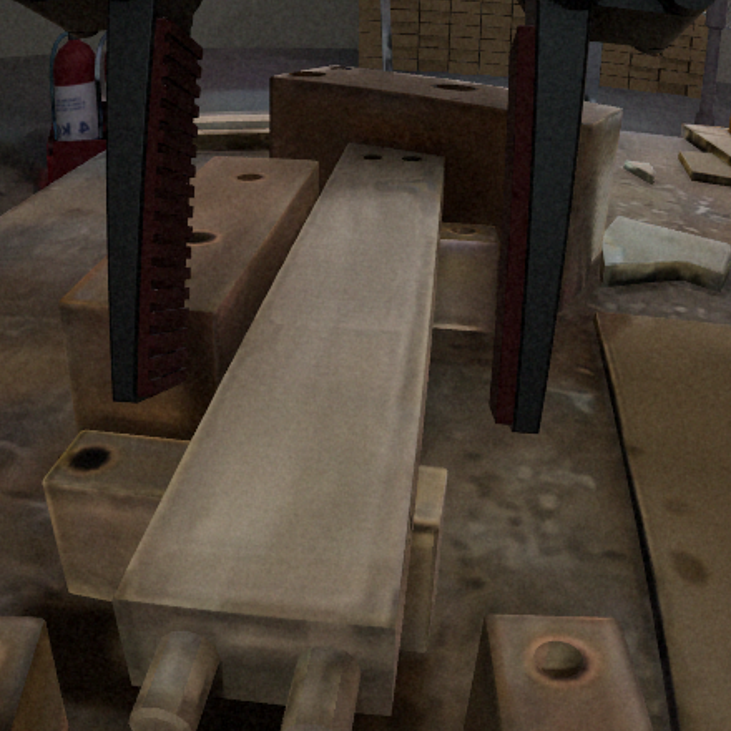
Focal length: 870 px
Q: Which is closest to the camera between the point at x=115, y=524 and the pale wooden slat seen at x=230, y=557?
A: the pale wooden slat seen at x=230, y=557
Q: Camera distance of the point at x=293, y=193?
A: Around 27.5 cm.
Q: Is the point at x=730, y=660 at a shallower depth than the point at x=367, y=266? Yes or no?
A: yes
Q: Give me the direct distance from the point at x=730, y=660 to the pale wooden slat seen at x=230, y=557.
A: 12.1 cm or so.
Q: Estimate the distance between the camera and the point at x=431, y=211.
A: Approximately 28.9 cm.
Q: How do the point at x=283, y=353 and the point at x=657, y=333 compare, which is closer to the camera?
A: The point at x=283, y=353 is nearer.
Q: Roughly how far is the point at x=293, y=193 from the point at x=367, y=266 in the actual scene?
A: I get 4.8 cm.
